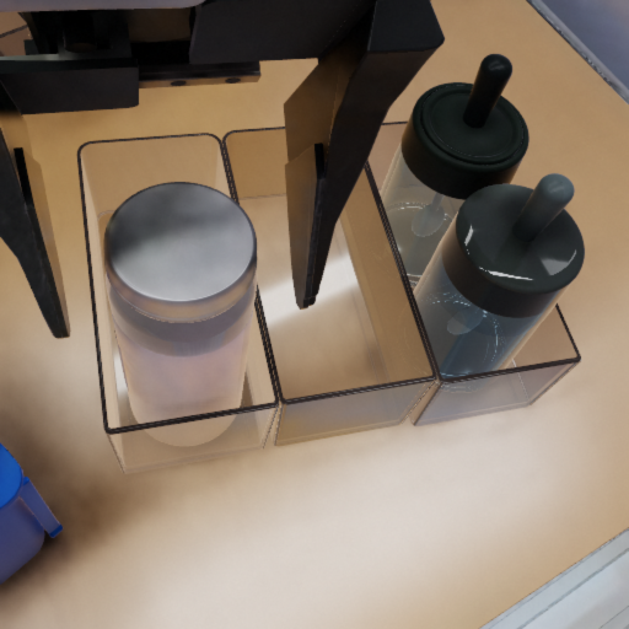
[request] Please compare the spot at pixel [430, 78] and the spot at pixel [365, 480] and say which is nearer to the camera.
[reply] spot at pixel [365, 480]
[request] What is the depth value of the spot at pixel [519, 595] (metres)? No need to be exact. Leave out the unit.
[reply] 0.37
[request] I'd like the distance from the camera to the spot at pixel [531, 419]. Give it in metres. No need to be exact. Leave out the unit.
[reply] 0.42
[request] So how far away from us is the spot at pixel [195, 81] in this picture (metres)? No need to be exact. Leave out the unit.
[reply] 0.26
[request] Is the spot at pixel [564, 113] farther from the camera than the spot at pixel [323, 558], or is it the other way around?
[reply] spot at pixel [564, 113]
